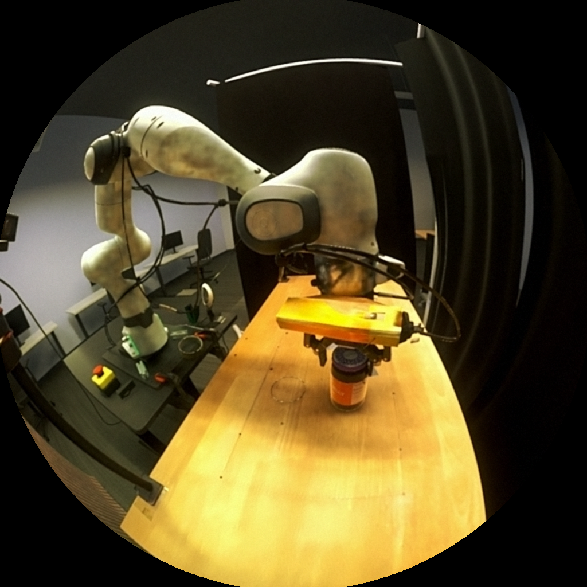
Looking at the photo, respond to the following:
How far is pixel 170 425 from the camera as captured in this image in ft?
3.690

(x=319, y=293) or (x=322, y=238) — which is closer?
(x=322, y=238)

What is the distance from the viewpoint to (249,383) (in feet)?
1.510

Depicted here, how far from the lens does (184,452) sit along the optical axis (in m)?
0.281

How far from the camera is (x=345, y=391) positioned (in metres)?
0.326

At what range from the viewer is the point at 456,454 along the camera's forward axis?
0.197 metres

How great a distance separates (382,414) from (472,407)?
2.190ft

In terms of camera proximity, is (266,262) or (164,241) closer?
(164,241)

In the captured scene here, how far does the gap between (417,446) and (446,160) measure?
94.5cm

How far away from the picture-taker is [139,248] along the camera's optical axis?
0.492m

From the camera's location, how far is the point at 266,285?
119.3cm

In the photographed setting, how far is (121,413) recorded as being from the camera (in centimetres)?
36.3

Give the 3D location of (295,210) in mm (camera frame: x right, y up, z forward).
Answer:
(2, 88, 204)

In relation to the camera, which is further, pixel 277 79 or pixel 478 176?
pixel 277 79

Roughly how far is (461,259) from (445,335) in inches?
15.32

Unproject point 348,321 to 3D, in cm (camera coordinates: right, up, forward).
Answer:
(5.5, -2.8, 19.8)

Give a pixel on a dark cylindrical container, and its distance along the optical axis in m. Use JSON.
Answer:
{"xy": [351, 399], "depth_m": 0.334}

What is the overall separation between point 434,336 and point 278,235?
19.7 cm
